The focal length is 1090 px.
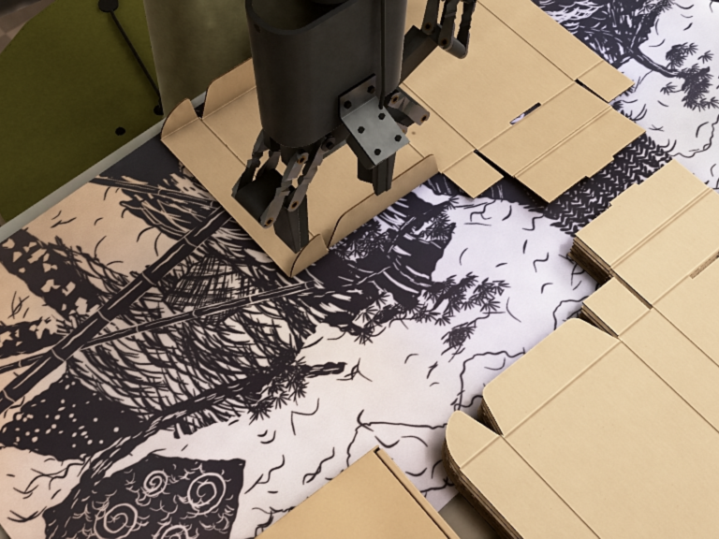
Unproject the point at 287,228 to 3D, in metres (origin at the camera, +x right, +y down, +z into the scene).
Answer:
(-0.047, -0.027, 0.709)

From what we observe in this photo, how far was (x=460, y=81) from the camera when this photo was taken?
3.195ft

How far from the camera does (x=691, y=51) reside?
100.6 centimetres

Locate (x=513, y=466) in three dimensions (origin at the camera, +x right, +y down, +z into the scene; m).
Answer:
(0.108, 0.138, 0.766)

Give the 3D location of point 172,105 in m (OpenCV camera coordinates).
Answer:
(-0.212, -0.186, 1.235)

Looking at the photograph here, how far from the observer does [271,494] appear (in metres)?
0.774

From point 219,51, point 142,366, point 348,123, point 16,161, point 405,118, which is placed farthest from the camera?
point 16,161

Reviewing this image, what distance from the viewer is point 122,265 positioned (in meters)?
0.866

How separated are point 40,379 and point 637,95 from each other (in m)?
0.565

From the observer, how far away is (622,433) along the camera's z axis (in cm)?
78.2

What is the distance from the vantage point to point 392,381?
0.823 meters

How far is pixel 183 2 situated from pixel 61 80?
1.384ft

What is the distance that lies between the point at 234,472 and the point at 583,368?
10.50 inches

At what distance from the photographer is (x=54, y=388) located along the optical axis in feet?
2.654

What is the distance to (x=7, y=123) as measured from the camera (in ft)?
4.556

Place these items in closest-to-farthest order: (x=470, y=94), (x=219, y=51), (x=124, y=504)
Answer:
(x=124, y=504), (x=470, y=94), (x=219, y=51)

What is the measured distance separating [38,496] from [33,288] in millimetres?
171

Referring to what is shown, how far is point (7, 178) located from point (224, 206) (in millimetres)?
560

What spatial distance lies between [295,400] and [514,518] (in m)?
0.182

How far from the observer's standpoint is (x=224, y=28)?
1098mm

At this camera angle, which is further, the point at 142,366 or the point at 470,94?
the point at 470,94

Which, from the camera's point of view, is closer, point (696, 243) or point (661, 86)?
point (696, 243)

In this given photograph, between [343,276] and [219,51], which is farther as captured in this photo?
[219,51]
